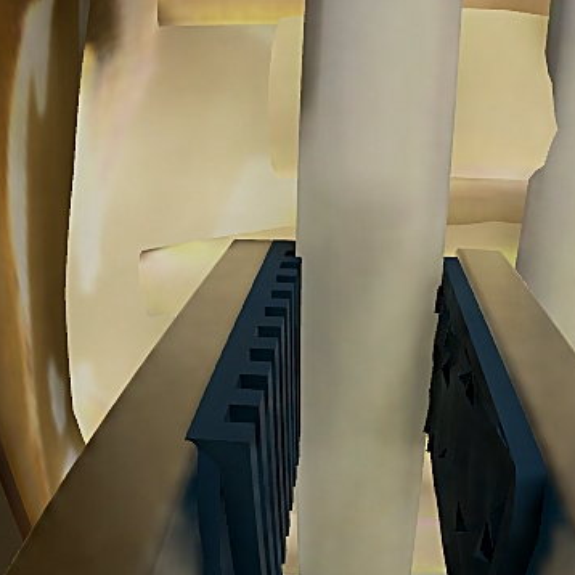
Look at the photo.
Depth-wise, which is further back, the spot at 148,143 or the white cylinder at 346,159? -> the spot at 148,143
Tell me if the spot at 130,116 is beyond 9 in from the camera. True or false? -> false
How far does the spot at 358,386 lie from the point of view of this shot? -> 2.6 in
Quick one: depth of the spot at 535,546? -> 1.3 in
